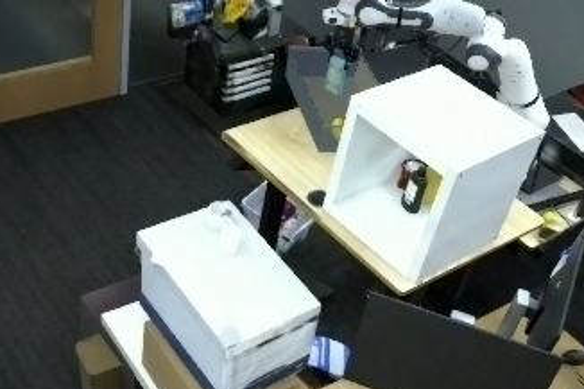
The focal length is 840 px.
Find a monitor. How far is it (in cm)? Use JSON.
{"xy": [550, 327], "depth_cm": 220.8}
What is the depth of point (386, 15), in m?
2.766
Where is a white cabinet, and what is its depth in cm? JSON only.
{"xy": [450, 117], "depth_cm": 238.2}
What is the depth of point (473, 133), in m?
2.337
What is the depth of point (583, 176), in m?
3.346
